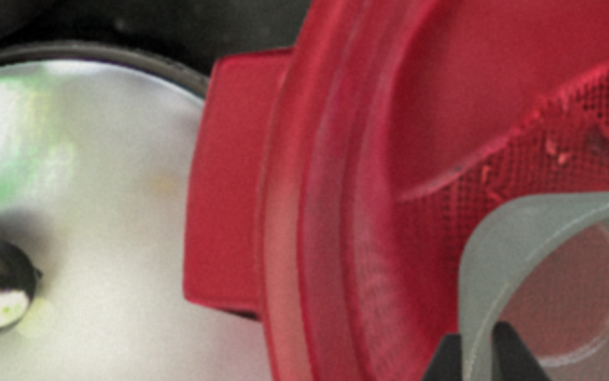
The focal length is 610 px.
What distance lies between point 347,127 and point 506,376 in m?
0.07

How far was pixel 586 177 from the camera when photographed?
0.657 ft

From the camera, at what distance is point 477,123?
20.4 cm

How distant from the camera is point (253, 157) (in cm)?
12.4

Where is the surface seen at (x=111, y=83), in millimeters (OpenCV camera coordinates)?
(-60, -36, 213)

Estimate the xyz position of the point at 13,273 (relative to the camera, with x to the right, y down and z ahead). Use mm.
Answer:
(-77, 22, 195)

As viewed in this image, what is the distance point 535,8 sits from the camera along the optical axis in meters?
0.20

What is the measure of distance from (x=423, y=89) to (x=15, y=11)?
13.3 centimetres

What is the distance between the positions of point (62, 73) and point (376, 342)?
136 mm

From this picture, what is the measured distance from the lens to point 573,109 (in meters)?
0.20

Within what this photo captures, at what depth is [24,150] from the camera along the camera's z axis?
8.34 inches

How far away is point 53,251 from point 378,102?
0.380 feet

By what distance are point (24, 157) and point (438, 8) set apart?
0.14 m

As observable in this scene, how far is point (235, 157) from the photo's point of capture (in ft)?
0.41

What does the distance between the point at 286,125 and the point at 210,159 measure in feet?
0.06

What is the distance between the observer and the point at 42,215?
0.21 meters

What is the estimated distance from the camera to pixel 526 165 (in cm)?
20.3

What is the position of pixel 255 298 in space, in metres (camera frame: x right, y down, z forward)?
(-0.008, 0.020, 0.126)
